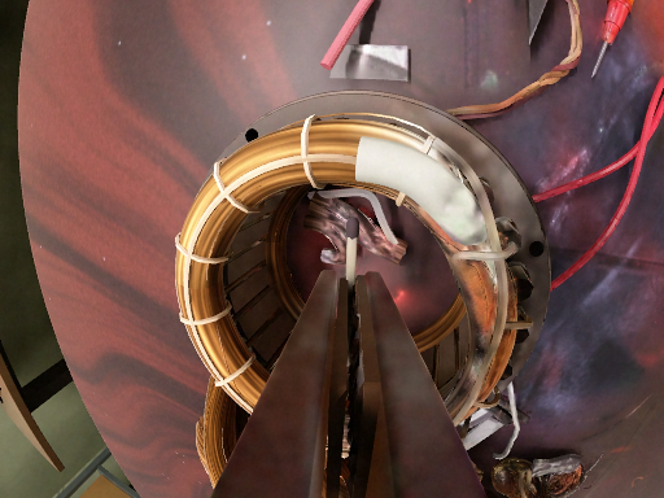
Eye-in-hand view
please estimate depth for the stator located at column 468, row 205
Round it. Answer in a sentence.
Answer:
I'd say 0.06 m.
What's the camera depth reading for the spot at column 253, row 117? Round it. Tell me briefly.
Answer:
0.13 m, roughly.
From the camera, how far is the flat grey rectangle located at column 391, row 69? Round it. Answer in a sentence.
Answer:
The depth is 0.11 m.
Tell me how far into the scene the red wire located at column 646, row 126 sits, measured from the camera. Round it. Answer in a sentence.
Answer:
It's about 0.07 m away.
